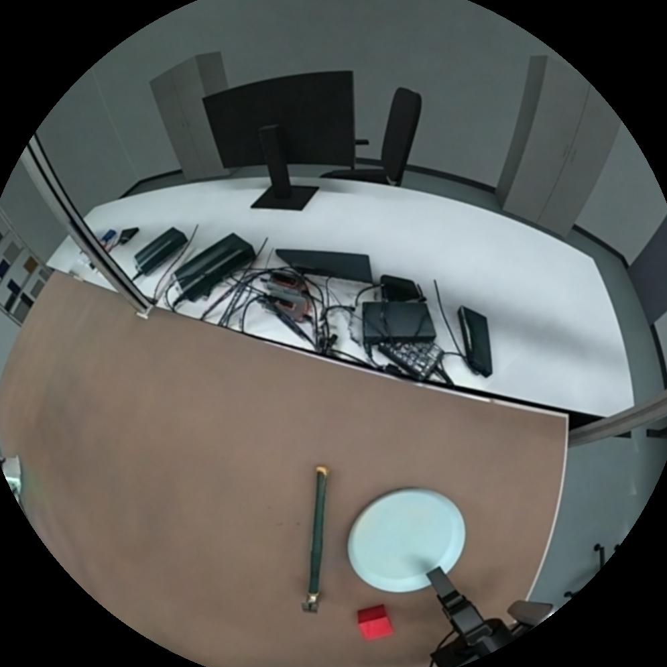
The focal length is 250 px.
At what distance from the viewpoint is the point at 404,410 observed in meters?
0.435

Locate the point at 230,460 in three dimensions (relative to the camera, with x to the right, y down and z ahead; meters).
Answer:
(-0.196, 0.243, 0.402)

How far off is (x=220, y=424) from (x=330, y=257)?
0.480 meters

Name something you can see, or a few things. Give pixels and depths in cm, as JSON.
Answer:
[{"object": "hammer", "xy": [316, 550], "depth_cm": 28.0}, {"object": "power brick", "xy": [171, 235], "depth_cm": 72.8}, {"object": "flat black panel", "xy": [322, 263], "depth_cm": 61.6}, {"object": "plate", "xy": [417, 546], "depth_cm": 23.7}]

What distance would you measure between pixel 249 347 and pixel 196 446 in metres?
0.246

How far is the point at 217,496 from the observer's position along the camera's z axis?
14.34 inches

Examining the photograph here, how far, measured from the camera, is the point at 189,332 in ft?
1.803

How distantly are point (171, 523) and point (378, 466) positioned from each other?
0.448 m

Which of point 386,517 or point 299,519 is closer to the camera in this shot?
point 386,517

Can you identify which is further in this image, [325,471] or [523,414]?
[523,414]

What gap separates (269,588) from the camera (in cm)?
26.8

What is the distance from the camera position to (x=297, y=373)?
0.485 metres

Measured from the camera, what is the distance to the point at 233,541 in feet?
1.046

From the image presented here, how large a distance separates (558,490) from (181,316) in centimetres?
102.3

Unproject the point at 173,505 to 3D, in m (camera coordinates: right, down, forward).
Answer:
(-0.331, 0.356, 0.347)

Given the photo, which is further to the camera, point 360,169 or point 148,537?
point 360,169

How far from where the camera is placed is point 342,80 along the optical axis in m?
0.418

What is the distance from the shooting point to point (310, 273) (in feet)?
1.990
